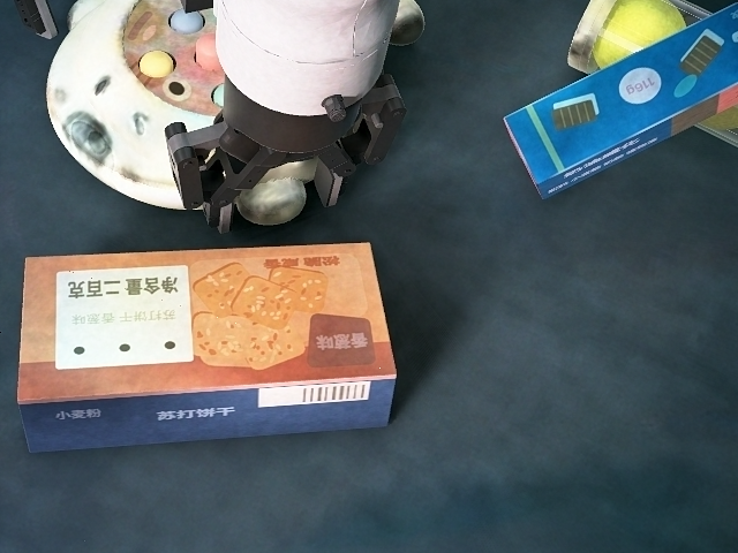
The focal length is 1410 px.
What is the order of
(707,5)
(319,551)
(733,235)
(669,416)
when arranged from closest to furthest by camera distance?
(319,551)
(669,416)
(733,235)
(707,5)

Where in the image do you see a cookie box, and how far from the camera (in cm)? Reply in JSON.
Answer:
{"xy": [614, 103], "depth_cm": 87.2}

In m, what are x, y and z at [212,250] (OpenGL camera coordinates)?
(-0.089, 0.015, -0.802)

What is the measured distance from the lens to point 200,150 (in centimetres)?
78.1

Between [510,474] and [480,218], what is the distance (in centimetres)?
18.4

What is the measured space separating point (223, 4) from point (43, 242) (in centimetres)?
25.1

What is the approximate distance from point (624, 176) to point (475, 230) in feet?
0.374

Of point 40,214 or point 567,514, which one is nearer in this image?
point 567,514

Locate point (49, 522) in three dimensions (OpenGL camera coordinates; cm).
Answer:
(-17.1, -13.2, -75.6)

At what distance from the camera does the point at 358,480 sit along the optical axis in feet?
2.578

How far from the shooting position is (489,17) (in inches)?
39.97

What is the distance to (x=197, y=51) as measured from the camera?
35.02 inches

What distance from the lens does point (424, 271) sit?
87.6 cm

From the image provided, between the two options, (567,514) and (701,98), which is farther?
(701,98)

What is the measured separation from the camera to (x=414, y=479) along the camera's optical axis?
0.789 metres

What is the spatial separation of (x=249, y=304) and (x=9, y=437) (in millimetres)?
152

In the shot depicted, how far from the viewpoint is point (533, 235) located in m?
0.899

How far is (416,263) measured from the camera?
0.879 m
